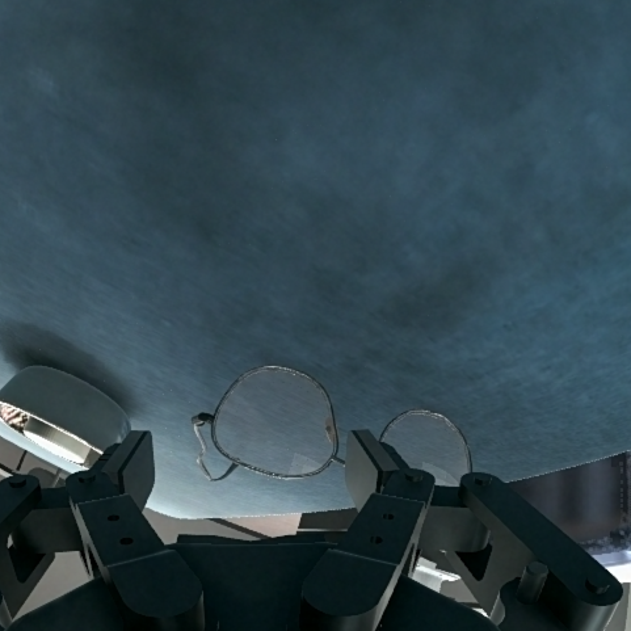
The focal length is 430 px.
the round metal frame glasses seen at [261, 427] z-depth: 17 centimetres
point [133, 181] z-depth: 12 centimetres
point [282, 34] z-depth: 8 centimetres
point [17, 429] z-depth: 29 centimetres
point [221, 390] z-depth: 23 centimetres
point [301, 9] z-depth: 8 centimetres
